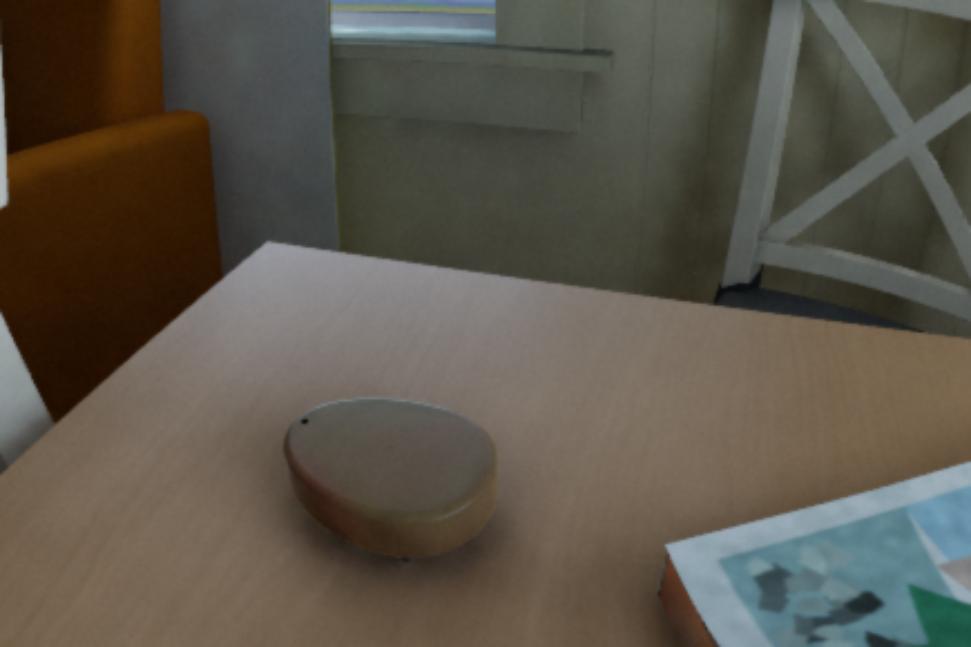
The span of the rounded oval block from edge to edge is 6.2 centimetres.
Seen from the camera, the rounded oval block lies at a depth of 22.1 centimetres.
